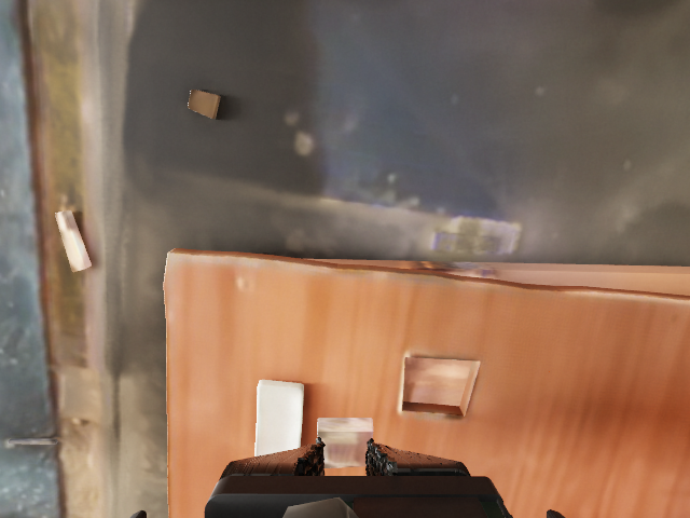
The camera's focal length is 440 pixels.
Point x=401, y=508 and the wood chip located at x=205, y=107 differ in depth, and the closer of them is point x=401, y=508.
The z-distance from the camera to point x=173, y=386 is 21.9 cm.
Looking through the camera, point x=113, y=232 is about 22.4 cm away.
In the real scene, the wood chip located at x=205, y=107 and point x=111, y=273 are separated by 9.9 cm, point to point.
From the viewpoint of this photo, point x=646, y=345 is 21.9 cm away.
